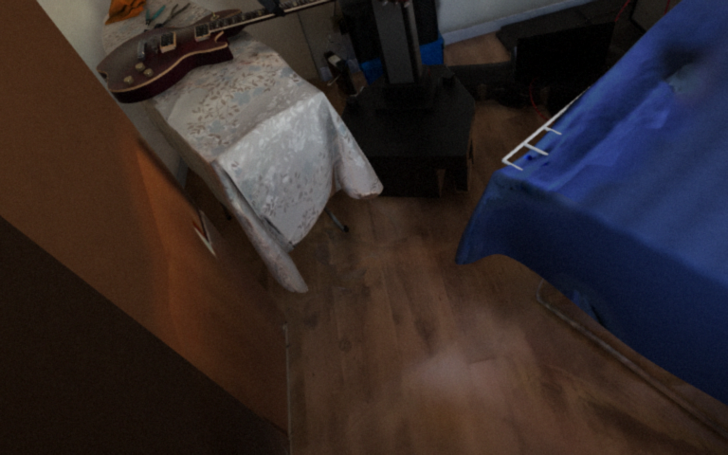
Does the wine red guitar at <164, 47> fall at a range of less than 9.6ft from the camera? True or false?
true

Estimate depth: the black open laptop at <574, 56>. A rough figure will do. Tell me briefly.
The range from the camera to the black open laptop at <574, 56> is 7ft.

Estimate how far from the lens the spot at pixel <602, 423> is. A rough figure will do. Tell me briefly.
In camera coordinates, the spot at pixel <602, 423> has a depth of 4ft.

